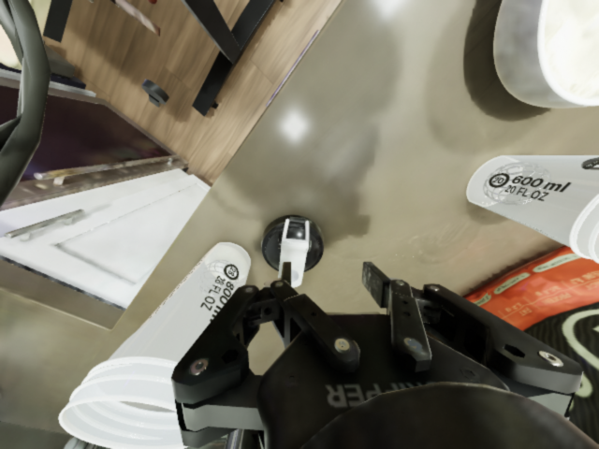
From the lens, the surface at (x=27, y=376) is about forty-one centimetres away.
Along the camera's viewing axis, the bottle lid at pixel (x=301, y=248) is twenty-two centimetres out.
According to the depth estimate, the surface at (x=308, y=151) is twenty-two centimetres from the camera.
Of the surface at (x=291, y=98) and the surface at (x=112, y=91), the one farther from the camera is the surface at (x=112, y=91).
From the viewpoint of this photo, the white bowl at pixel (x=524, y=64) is fourteen centimetres away.
